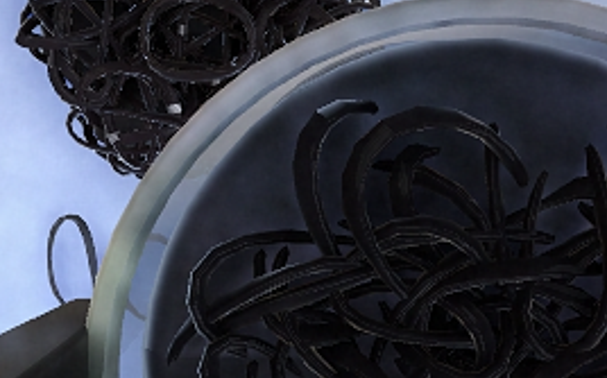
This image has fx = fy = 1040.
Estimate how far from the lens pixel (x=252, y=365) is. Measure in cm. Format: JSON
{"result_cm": 10.9}
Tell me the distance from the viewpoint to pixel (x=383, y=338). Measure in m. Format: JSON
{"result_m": 0.107}
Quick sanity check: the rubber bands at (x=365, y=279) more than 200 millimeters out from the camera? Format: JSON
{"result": false}
